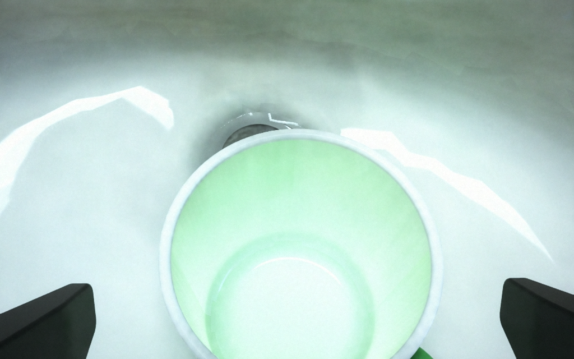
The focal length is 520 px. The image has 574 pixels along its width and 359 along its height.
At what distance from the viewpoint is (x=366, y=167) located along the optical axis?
0.157 metres

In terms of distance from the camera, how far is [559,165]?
22.1 cm

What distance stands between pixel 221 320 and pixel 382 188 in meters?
0.090

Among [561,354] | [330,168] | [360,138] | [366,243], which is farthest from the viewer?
[360,138]

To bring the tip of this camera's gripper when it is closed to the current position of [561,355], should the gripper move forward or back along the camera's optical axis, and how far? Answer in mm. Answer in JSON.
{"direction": "back", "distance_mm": 21}

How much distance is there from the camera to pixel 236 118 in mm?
257

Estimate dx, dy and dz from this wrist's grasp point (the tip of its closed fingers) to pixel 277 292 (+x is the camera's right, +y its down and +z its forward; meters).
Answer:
(-0.007, 0.020, 0.104)

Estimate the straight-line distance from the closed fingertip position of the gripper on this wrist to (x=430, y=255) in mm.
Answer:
47

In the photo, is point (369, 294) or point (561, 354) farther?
point (369, 294)

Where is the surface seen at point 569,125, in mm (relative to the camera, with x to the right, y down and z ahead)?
(118, -22, 217)

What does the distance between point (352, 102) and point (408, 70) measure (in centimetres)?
3.0

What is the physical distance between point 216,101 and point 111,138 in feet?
0.169

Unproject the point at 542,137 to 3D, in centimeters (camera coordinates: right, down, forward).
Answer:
(10.9, -1.8, 22.4)

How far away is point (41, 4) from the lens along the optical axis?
0.730 feet

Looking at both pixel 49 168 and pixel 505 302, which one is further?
pixel 49 168

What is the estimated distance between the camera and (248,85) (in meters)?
0.253

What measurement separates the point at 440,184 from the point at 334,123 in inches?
2.22

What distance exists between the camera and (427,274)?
14.1 cm

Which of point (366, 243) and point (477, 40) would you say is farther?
point (477, 40)

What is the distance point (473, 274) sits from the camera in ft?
0.727

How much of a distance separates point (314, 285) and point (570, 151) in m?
0.121

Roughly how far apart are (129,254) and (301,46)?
124 millimetres

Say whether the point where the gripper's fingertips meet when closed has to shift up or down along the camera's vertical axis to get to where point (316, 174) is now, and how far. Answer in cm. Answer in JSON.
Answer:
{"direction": "up", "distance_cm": 2.8}

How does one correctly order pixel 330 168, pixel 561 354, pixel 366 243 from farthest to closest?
pixel 366 243
pixel 330 168
pixel 561 354

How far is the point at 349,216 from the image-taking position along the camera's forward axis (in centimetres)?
18.7

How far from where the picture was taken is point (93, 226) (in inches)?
8.84

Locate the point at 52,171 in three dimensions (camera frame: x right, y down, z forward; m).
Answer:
(-0.103, -0.003, 0.229)
